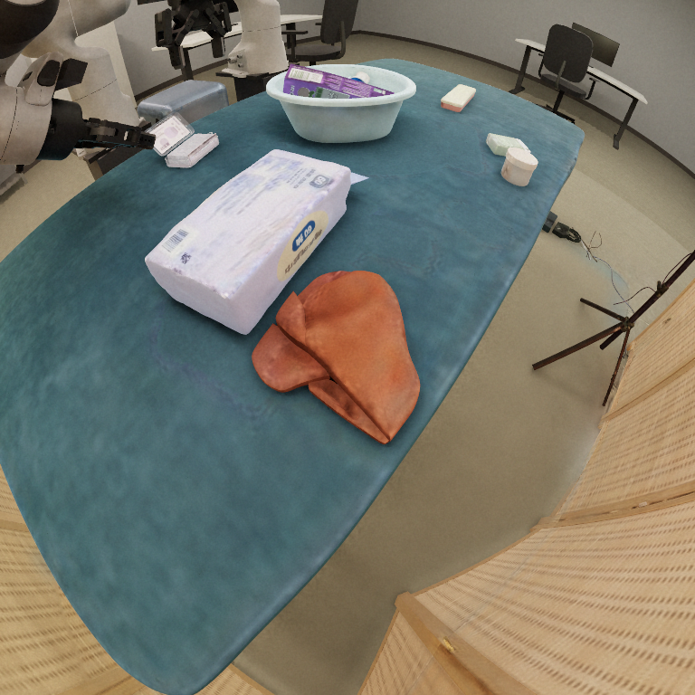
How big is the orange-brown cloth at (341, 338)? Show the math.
True span ≈ 13.5 cm
Endpoints: (280, 308), (418, 378)
Apparent span = √((418 − 280)² + (378 − 308)²) = 155 px
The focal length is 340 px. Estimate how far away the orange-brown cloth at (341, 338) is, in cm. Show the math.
Depth = focal length × true span ÷ apparent span = 340 × 13.5 ÷ 155 = 29.6 cm
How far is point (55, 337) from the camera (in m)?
0.30
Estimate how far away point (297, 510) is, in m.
0.24
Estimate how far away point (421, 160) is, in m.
0.48
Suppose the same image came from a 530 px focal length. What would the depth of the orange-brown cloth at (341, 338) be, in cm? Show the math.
Depth = focal length × true span ÷ apparent span = 530 × 13.5 ÷ 155 = 46.2 cm
